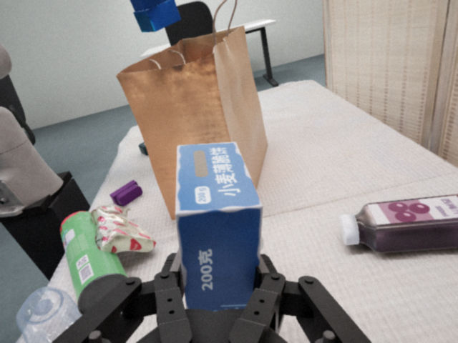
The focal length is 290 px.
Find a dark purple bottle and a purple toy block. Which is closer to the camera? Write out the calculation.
Dark purple bottle: at (433, 218), depth ~ 35.9 cm
Purple toy block: at (131, 189), depth ~ 64.1 cm
Depths: 35.9 < 64.1
Answer: dark purple bottle
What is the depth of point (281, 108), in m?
0.92
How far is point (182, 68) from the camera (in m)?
0.40
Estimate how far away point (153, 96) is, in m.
0.43
